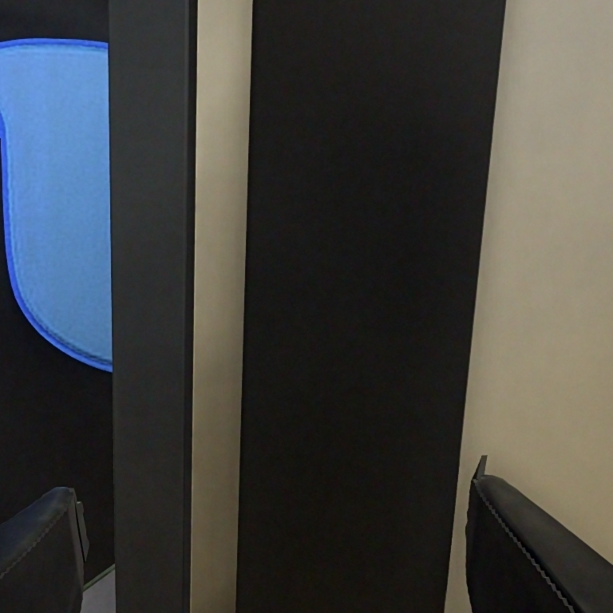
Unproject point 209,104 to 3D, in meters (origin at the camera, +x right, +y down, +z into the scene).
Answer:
(-0.017, -0.036, 0.121)

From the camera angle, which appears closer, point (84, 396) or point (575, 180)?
point (575, 180)

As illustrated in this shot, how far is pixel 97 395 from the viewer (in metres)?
0.64

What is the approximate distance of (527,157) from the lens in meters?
0.11

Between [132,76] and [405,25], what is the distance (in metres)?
0.06

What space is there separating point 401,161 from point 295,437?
0.04 metres

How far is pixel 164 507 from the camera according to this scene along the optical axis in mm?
141

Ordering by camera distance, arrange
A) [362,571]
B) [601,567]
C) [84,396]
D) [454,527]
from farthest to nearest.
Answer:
[84,396] > [454,527] > [362,571] > [601,567]

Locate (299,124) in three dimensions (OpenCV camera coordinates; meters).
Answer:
(-0.001, -0.023, 0.084)

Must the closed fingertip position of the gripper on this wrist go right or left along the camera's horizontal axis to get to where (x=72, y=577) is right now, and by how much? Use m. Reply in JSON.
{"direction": "left", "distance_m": 0.027}

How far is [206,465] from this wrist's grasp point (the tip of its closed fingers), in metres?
0.04

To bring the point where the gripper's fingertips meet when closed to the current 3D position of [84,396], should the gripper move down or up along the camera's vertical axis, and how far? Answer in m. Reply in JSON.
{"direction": "down", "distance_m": 0.055}

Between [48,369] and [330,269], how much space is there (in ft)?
2.00

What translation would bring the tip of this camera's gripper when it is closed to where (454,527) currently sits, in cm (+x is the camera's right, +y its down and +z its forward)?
(3.2, 1.1, 2.9)

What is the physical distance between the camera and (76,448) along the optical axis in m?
0.66

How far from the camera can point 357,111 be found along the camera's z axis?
82 millimetres

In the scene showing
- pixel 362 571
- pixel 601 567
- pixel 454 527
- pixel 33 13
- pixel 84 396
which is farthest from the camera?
pixel 84 396

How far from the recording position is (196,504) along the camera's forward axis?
0.452ft

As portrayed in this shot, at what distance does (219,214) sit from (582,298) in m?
0.07

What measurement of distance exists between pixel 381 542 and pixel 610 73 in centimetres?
8.0

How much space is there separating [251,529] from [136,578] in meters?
0.06

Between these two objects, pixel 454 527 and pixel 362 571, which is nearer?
pixel 362 571

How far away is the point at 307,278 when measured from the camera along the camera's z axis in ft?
0.29

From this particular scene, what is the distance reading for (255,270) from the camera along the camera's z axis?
89mm

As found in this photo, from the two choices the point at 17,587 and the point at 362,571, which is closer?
the point at 17,587

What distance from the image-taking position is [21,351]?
2.091 feet

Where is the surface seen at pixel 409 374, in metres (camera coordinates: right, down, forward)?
(0.013, 0.009, 0.087)
